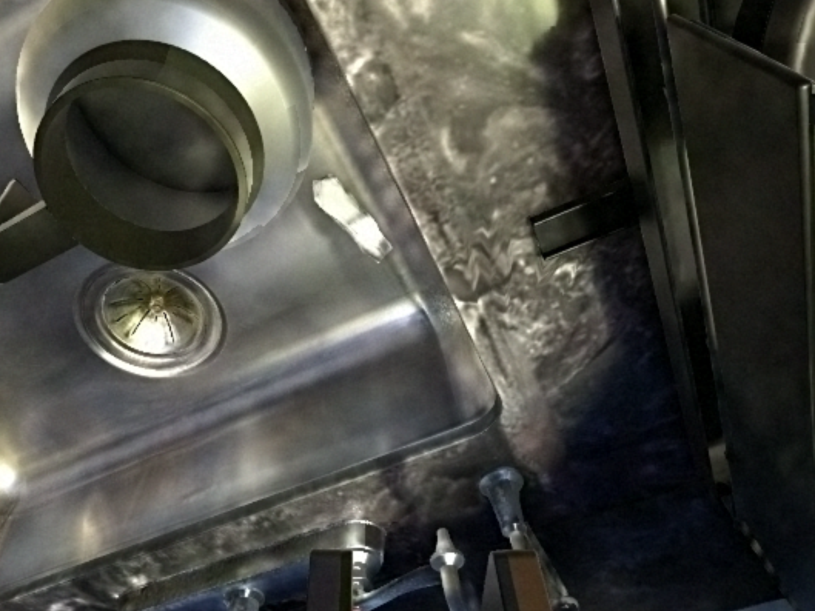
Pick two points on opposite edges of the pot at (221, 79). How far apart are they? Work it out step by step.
Actual size ≈ 15.6 cm
Edges: (15, 89), (304, 175)
Size in the image = sqrt((304 - 15)^2 + (175 - 89)^2) = 302 px
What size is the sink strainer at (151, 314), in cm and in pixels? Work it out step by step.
Actual size ≈ 8.8 cm
Edges: (103, 314), (204, 314)
Size in the image = 204 - 103 = 101 px
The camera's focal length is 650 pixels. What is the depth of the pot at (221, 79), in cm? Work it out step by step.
Distance from the camera = focal length * actual size / size in the image = 650 * 15.6 / 302 = 33.6 cm
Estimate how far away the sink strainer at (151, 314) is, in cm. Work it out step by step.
Distance from the camera = focal length * actual size / size in the image = 650 * 8.8 / 101 = 56.6 cm
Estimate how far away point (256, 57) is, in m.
0.331
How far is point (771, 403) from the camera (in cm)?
27.2
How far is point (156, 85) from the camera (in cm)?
28.5
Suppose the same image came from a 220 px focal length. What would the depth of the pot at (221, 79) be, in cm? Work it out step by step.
Distance from the camera = focal length * actual size / size in the image = 220 * 15.6 / 302 = 11.4 cm
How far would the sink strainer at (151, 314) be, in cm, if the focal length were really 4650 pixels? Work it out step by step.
Distance from the camera = focal length * actual size / size in the image = 4650 * 8.8 / 101 = 405.1 cm
